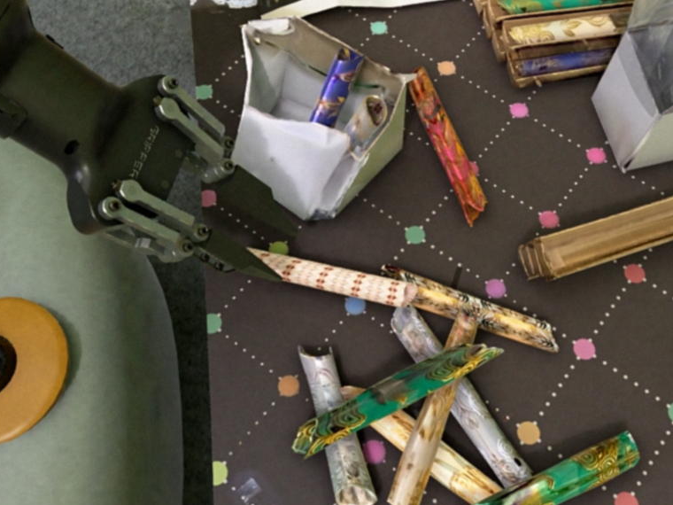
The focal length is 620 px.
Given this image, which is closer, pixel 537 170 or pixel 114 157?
pixel 114 157

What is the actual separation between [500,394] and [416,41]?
0.29 metres

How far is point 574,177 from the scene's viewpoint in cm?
45.7

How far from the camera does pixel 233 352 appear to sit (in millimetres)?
411

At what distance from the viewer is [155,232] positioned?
31.4 cm

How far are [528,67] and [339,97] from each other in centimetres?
16.7

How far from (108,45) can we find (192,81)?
0.14 meters

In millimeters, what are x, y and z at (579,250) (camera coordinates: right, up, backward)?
(157, 1, -396)

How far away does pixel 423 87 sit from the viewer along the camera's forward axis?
47.5cm

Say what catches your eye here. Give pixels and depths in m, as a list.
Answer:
- purple roll (328, 114): 0.420 m
- green roll (586, 475): 0.341 m
- empty box (560, 252): 0.394 m

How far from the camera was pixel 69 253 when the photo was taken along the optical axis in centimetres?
44.6

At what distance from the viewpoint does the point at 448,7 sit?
0.53 metres

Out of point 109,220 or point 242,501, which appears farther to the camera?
point 242,501

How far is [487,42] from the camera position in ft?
1.69

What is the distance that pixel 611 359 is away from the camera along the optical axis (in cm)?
39.8

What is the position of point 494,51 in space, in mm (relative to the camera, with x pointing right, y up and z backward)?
(128, 162, -506)

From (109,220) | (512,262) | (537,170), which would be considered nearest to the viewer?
(109,220)

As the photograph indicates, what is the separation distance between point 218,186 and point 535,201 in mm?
228
